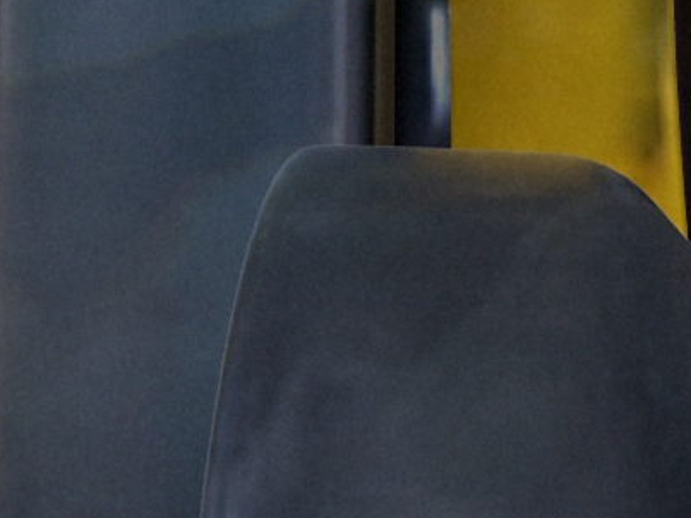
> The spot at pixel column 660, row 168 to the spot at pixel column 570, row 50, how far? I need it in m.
About 0.026 m, straight-line.
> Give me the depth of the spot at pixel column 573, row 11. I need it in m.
Close to 0.252 m.
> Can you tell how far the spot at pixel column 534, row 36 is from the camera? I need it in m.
About 0.252 m.
